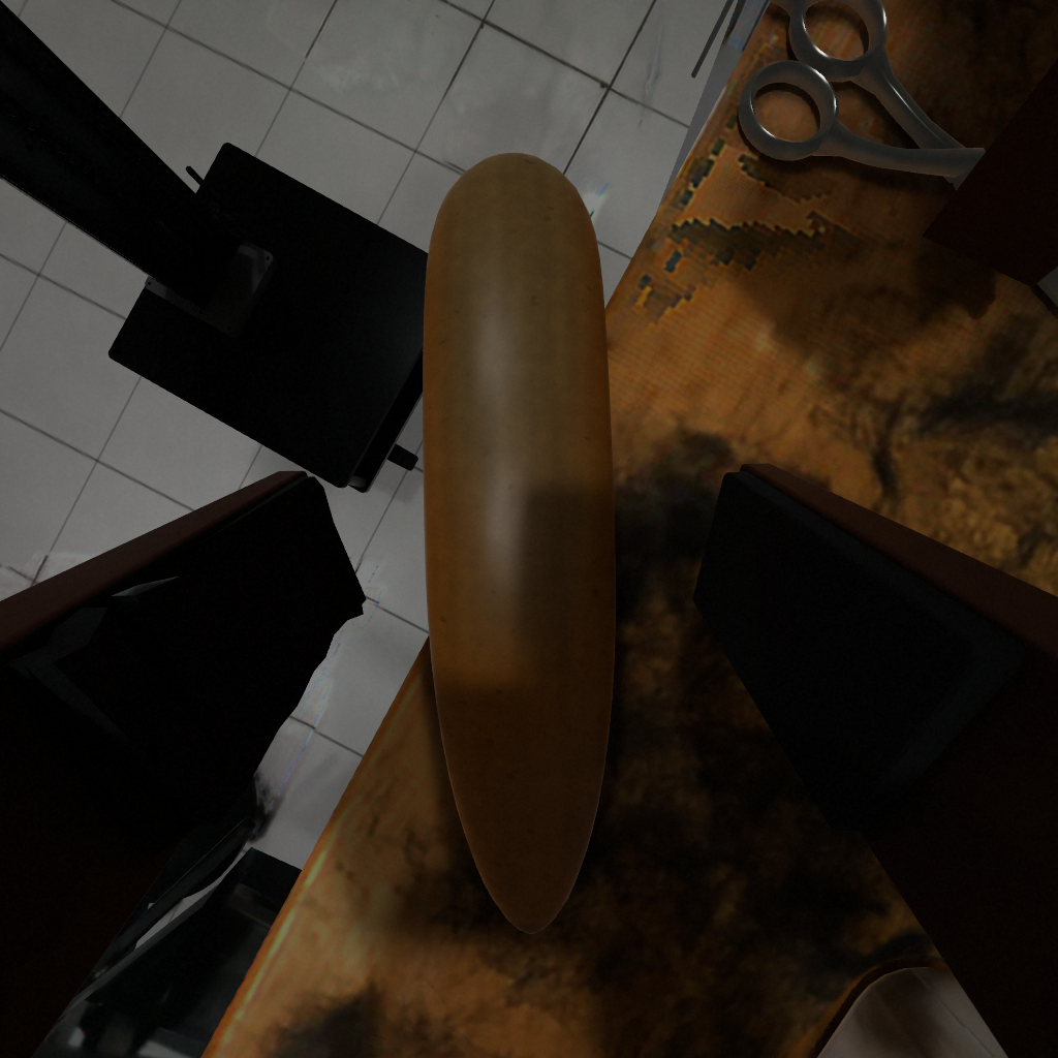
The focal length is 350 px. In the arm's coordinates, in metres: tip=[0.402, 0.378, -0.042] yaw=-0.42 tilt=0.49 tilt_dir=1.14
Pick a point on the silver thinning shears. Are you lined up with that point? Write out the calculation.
Silver thinning shears: pixel (954, 166)
Going straight down, the gripper lands at: (524, 542)
Gap right in the image ≈ 0.112 m
Gap up in the image ≈ 0.095 m
Image right, in the arm's axes = (cos(yaw), sin(yaw)) = (cos(-0.42), sin(-0.42)) = (0.913, -0.408)
Image up, in the arm's axes = (-sin(yaw), cos(yaw)) = (0.408, 0.913)
Move = gap right * image right + gap up * image up = 0.112 * (0.913, -0.408) + 0.095 * (0.408, 0.913) = (0.141, 0.041) m
Target = tip + move = (0.402, 0.378) + (0.141, 0.041) = (0.543, 0.419) m
Length of the move = sqrt(0.141^2 + 0.041^2) = 0.147 m
Lined up (within 0.02 m)? 0.147 >= 0.02, so no
